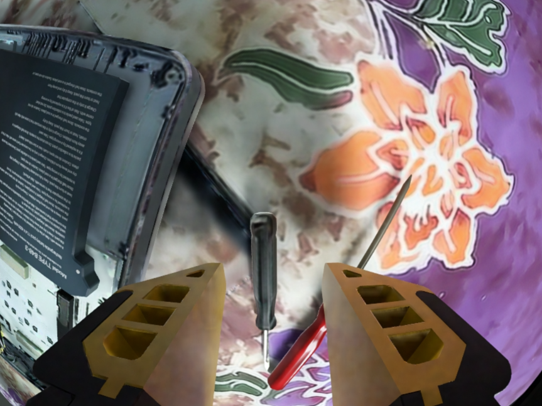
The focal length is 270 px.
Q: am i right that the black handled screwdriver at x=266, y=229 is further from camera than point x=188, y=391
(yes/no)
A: Yes.
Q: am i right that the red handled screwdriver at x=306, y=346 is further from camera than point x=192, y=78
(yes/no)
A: Yes.
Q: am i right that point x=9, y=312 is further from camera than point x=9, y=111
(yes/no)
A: Yes.
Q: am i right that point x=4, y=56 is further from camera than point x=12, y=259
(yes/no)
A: No.
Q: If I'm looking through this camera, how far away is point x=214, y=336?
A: About 0.080 meters.
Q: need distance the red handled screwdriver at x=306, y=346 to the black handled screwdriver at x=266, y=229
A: About 0.056 meters.
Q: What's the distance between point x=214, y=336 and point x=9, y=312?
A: About 0.142 meters.
